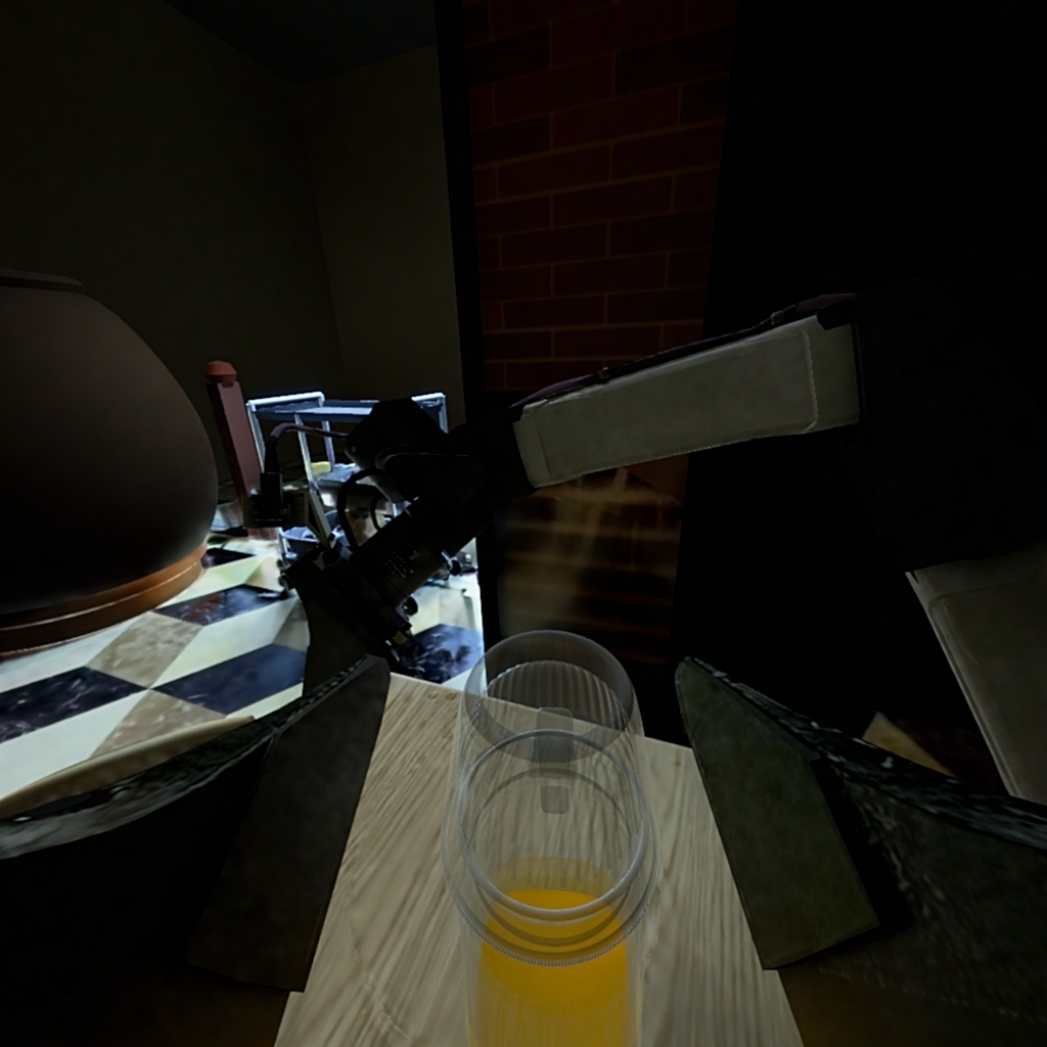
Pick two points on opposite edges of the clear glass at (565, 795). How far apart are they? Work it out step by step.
Physical size: about 7.4 cm
Edge pixels: (442, 814), (652, 783)
Size in the image = sqrt((652 - 442)^2 + (814 - 783)^2) = 212 px
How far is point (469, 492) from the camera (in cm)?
29.5
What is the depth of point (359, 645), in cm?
31.0
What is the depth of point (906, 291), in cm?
17.2
